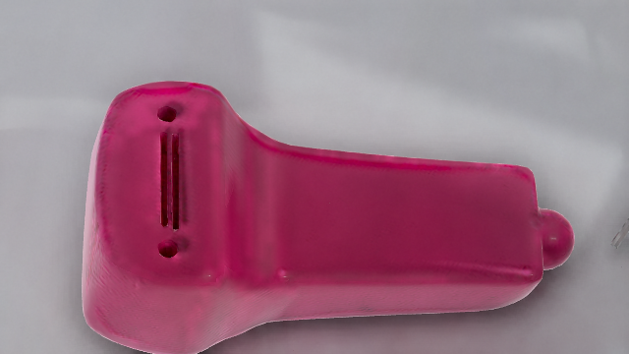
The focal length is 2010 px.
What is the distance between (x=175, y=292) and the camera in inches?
18.12

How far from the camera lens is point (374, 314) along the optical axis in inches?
19.77

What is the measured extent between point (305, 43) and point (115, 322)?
0.349 ft

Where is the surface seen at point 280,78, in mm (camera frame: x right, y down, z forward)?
(-9, -26, 538)

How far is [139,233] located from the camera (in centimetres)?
45.9

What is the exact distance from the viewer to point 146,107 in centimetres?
47.5

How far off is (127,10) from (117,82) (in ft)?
0.075

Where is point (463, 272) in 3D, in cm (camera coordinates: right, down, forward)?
(3.6, 2.3, 48.6)

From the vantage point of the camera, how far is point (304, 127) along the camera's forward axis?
53.1cm

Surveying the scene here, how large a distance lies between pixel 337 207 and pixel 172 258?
5.0 centimetres

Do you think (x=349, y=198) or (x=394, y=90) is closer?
(x=349, y=198)

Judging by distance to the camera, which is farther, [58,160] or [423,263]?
[58,160]

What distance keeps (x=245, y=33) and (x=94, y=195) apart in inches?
3.77

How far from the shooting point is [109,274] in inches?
18.12

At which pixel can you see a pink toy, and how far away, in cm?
(253,227), 47.8 cm

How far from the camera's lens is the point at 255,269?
47.3 centimetres

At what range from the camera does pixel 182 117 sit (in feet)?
1.559
